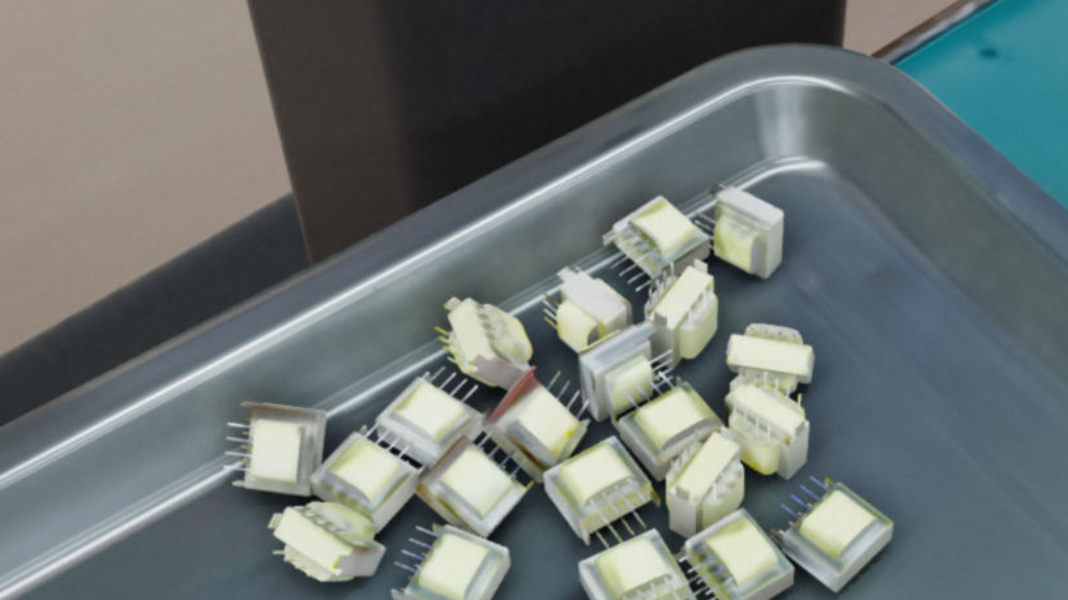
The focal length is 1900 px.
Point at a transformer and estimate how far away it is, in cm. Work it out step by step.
Position in the image: (580, 492)
Edge pixels: (566, 519), (641, 469)
Size in the image = √((641 - 566)² + (519 - 469)²) = 90 px
Actual size ≈ 1.8 cm
Distance from the camera = focal length × actual size / size in the image = 1900 × 1.8 / 90 = 38.0 cm
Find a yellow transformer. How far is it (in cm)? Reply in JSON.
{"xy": [444, 596], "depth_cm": 37.4}
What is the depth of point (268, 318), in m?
0.411
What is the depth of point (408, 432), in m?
0.399
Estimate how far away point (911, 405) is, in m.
0.413
